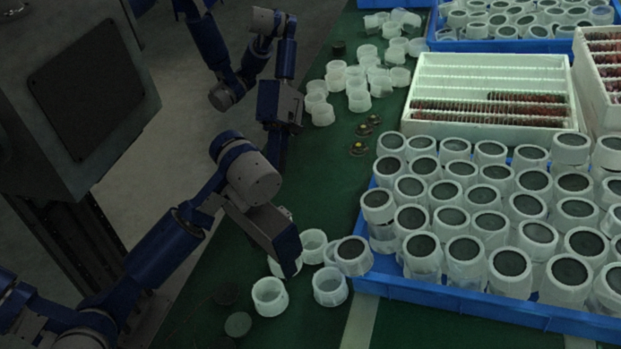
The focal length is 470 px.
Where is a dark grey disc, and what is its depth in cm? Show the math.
Position in the image: (224, 290)
Edges: (213, 293), (239, 293)
Span in the image = 239 - 213 = 26 px
Real span: about 5.3 cm
Depth = focal length * real span / span in the image = 470 * 5.3 / 26 = 95.8 cm
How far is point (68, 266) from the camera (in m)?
1.130
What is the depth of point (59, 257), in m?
1.112
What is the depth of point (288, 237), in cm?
69.9
